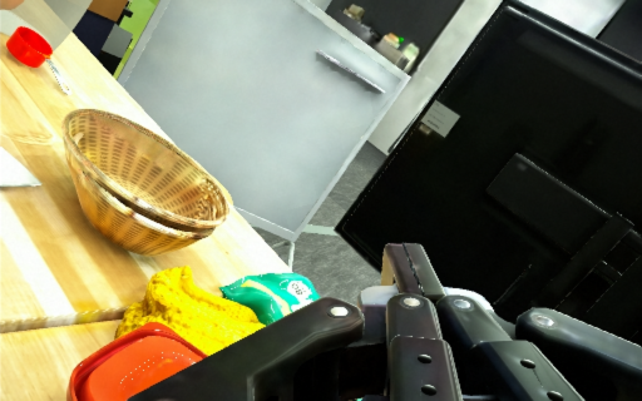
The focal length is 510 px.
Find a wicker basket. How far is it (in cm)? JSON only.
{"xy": [97, 211], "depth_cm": 54.6}
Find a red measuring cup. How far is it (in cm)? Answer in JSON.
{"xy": [18, 46], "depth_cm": 81.9}
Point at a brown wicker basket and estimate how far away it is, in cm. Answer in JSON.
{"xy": [117, 168], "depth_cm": 65.3}
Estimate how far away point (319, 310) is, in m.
0.119
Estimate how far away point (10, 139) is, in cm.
62.8
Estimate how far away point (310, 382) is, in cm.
12.8
